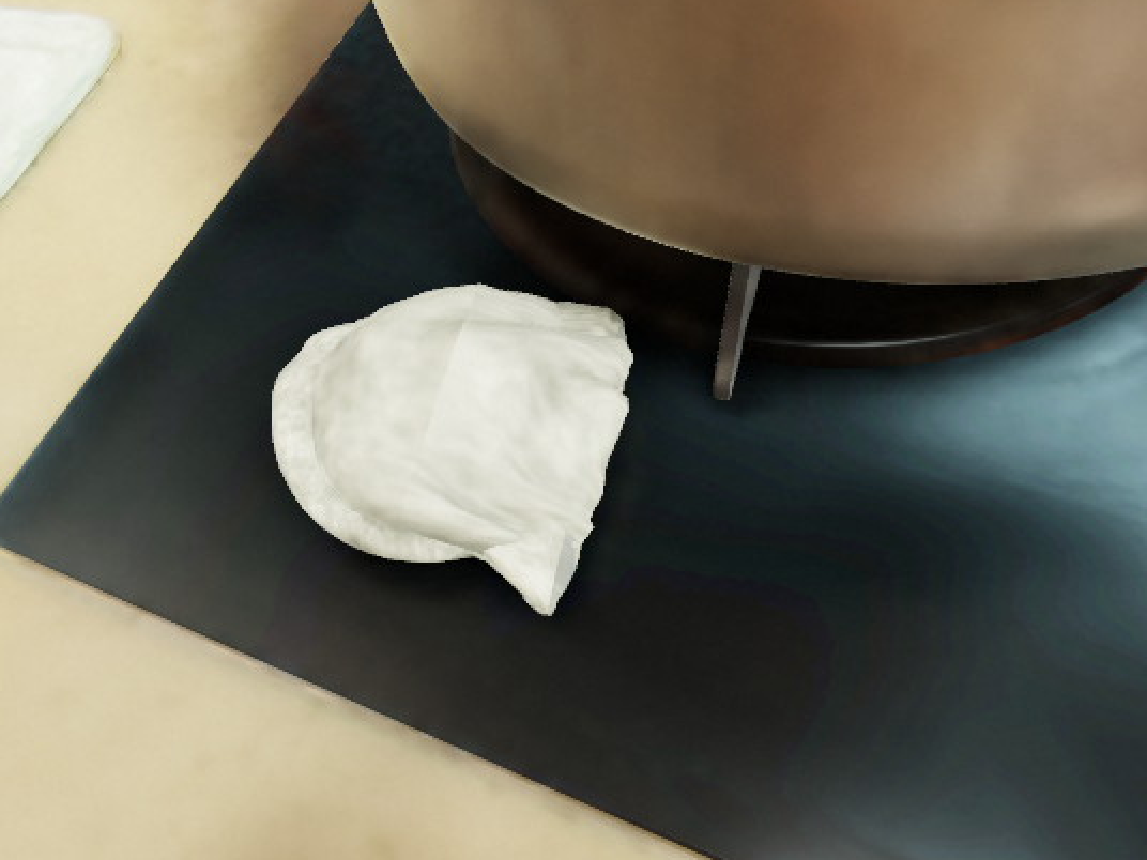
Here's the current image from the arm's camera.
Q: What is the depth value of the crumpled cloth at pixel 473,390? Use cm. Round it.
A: 22 cm
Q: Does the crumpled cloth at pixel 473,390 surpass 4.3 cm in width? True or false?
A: true
